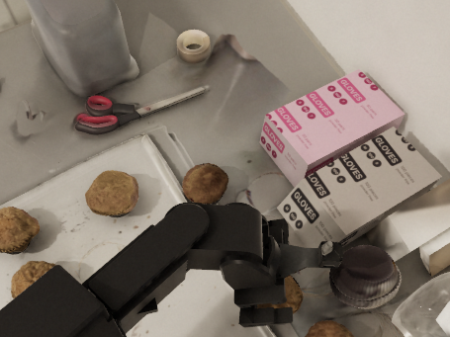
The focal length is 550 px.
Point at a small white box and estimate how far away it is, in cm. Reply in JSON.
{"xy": [408, 227], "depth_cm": 78.9}
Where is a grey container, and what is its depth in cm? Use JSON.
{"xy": [98, 55], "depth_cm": 90.2}
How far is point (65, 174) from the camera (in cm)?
92.2
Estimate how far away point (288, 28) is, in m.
1.045
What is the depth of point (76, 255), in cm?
86.5
